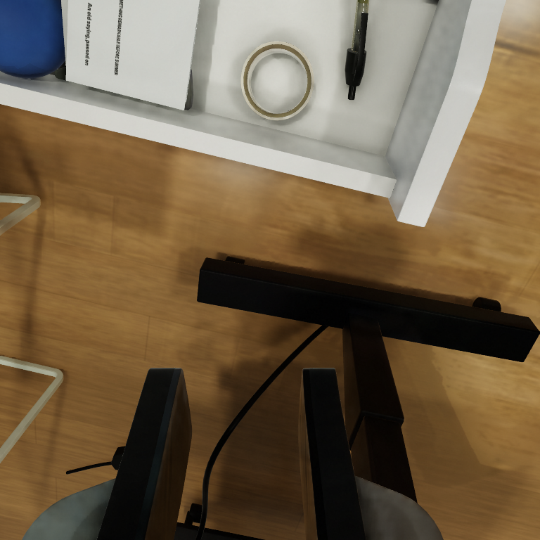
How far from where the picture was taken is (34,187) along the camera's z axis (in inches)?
35.65

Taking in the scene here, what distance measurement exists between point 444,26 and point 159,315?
89.4 cm

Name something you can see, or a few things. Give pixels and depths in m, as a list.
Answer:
- pale tape roll (247,91): 0.289 m
- black pen (352,79): 0.292 m

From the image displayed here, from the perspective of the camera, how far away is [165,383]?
86 millimetres

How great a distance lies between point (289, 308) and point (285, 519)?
0.88m

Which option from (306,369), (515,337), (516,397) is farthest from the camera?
(516,397)

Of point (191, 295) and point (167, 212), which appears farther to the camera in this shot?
point (191, 295)

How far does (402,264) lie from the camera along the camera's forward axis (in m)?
0.91

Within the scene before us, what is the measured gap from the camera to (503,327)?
79.0cm

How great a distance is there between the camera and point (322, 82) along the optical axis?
30.4 centimetres

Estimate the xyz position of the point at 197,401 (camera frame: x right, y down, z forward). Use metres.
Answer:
(-0.191, 0.346, 1.152)

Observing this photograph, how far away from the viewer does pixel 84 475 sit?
1345 millimetres

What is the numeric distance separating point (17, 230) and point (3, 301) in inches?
8.28

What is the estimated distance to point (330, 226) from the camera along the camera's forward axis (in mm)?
887

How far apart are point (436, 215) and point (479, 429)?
1.982 feet

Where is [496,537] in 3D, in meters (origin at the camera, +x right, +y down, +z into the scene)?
(0.670, 0.793, 1.303)

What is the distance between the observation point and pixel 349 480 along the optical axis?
0.225 ft

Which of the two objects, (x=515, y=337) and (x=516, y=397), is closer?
(x=515, y=337)
